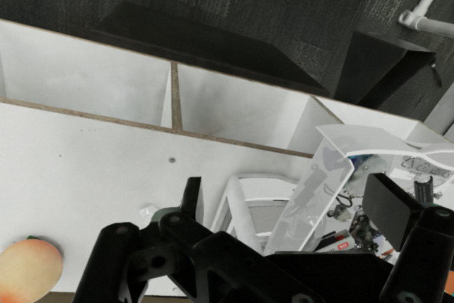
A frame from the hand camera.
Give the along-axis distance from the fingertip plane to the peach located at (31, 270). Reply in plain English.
The forward distance from the fingertips along the gripper's axis to the peach located at (31, 270) is 111mm.
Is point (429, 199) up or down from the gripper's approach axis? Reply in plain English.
To aim directly at point (429, 199), the end effector must shift, in its own frame, down.
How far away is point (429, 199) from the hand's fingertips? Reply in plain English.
The distance from the fingertips to point (429, 199) is 179mm.
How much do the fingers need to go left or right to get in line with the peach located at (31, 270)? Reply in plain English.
The lateral offset of the peach located at (31, 270) from the gripper fingertips is 253mm to the left.
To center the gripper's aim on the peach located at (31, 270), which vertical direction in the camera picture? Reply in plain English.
Pointing the TCP at the peach located at (31, 270) means moving it in the image down.
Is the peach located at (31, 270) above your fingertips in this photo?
No.
